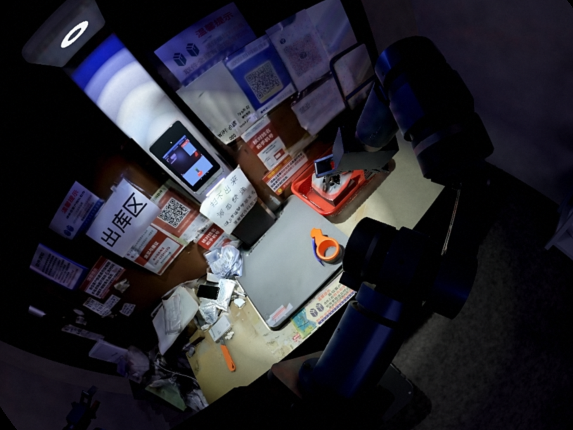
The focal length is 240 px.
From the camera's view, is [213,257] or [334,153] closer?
[334,153]

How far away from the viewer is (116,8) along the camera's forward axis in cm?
41.0

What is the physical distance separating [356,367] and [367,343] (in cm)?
3.5

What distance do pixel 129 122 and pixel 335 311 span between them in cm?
97.7

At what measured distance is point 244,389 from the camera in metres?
0.26

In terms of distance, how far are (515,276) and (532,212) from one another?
56.3 centimetres

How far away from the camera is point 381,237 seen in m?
0.28

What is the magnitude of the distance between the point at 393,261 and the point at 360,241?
50mm

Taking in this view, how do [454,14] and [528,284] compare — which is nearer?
[454,14]

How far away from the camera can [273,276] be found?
103.3 cm

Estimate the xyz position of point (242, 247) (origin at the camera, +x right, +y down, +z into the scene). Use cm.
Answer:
(-22.5, 16.6, 120.7)

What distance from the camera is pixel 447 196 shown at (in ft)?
3.71

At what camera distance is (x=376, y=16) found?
0.99 meters

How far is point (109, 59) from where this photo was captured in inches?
18.22

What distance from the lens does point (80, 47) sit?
1.254 feet

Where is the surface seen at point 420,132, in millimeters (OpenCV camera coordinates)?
(93, -57, 142)

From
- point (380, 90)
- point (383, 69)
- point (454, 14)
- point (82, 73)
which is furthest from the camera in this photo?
point (454, 14)
